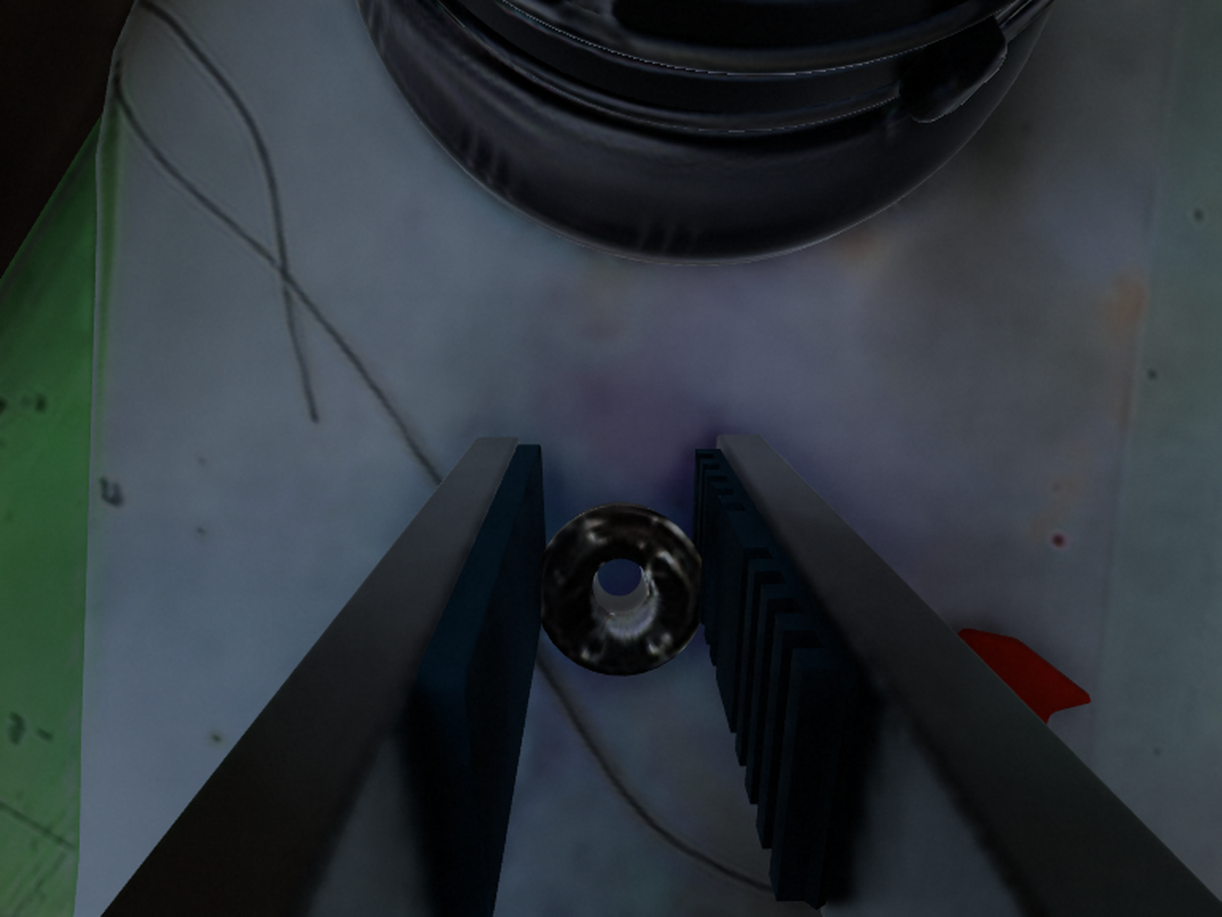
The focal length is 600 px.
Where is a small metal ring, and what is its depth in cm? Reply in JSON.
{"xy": [616, 643], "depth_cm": 7.7}
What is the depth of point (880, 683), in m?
0.033
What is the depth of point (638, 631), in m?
0.078
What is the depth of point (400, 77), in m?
0.074
